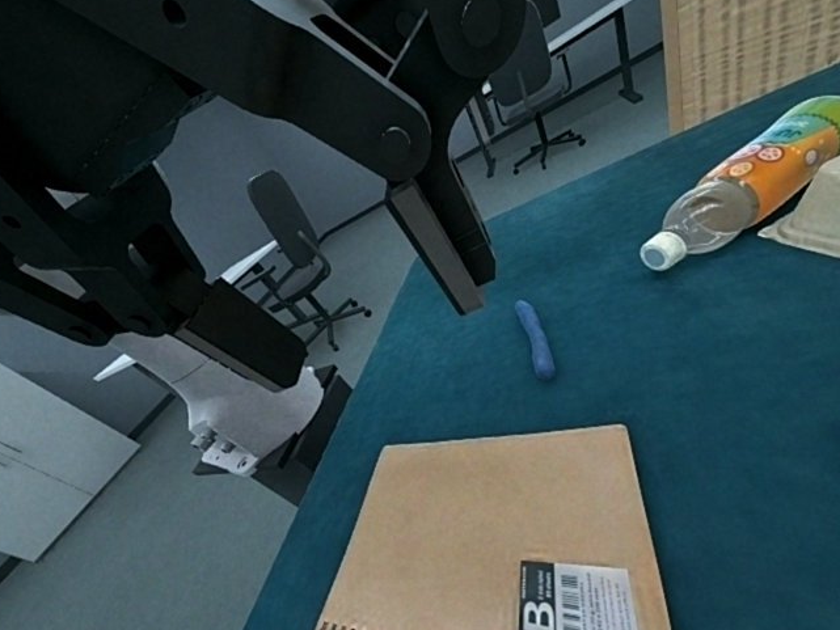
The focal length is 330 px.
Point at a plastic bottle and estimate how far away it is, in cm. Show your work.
Location: (750, 169)
Endpoints: (741, 148), (783, 202)
Size in pixels = sqrt((783 - 741)**2 + (202 - 148)**2) = 68 px
Physical size ~ 5.8 cm
Distance = focal length * physical size / size in pixels = 330 * 5.8 / 68 = 28.1 cm
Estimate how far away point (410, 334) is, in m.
0.47
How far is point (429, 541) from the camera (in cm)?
23.5
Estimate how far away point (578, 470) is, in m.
0.22
